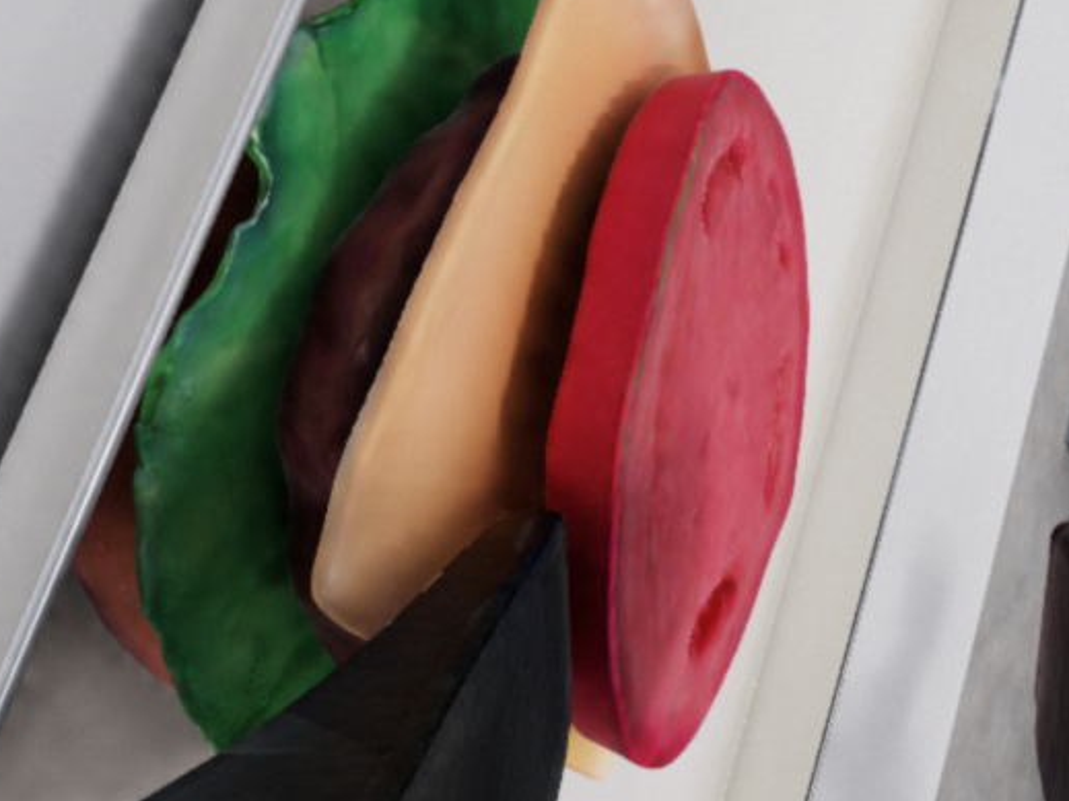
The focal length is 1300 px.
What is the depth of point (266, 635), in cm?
13.7
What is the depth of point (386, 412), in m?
0.110
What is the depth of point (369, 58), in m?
0.135
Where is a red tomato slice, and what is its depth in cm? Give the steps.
Position in the image: (682, 266)
Edges: (632, 761), (722, 70)
Apparent size = √((722 − 632)² + (761 − 70)²) = 697 px
True size ≈ 7.4 cm
Depth = focal length × true size ÷ apparent size = 1300 × 7.4 ÷ 697 = 13.8 cm
